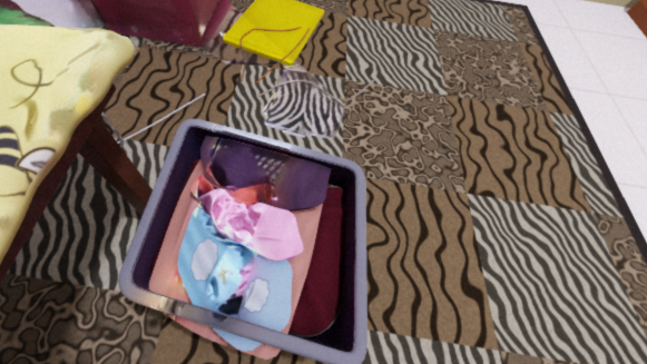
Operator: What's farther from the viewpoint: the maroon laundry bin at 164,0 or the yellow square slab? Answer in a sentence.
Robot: The yellow square slab lies farther out.
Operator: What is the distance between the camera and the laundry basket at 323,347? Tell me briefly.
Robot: Roughly 435 millimeters from the viewpoint.
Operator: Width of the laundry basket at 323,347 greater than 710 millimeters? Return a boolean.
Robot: False
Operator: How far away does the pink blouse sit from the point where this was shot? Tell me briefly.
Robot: Roughly 494 millimeters.
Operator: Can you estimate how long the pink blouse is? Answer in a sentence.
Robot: It comes to about 179 millimeters.
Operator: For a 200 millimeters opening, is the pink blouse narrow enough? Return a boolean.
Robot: True
